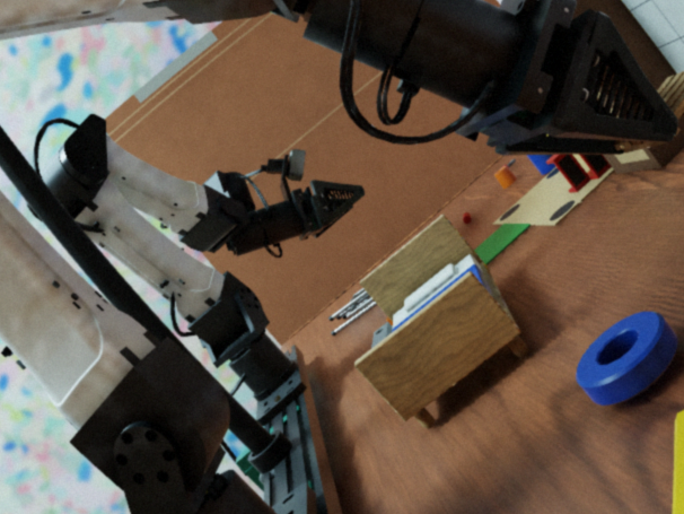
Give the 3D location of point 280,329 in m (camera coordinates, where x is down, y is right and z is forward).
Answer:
(0.151, -0.128, 1.509)

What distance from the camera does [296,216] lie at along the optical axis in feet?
3.507

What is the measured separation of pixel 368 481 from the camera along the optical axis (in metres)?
0.554

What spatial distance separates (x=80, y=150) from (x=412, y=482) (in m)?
0.541

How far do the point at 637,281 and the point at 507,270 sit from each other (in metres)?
0.280

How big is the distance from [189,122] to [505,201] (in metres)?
0.709

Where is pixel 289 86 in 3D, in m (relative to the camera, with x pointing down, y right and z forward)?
(-0.350, -0.112, 1.475)

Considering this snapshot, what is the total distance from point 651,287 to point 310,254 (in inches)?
42.21

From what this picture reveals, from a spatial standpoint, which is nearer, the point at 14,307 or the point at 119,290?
the point at 14,307

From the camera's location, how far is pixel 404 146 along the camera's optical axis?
1.497 meters

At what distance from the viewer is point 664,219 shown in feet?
1.790

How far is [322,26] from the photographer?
34.7cm

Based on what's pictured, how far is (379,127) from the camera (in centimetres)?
149.2

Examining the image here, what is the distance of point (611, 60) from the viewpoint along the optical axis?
0.349 m

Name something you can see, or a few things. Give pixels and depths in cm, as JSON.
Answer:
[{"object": "thick blue ring", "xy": [620, 379], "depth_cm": 35.5}, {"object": "bed", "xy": [415, 366], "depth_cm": 53.6}, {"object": "duckboard", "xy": [674, 90], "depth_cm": 38.8}]

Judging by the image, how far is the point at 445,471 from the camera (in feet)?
1.551
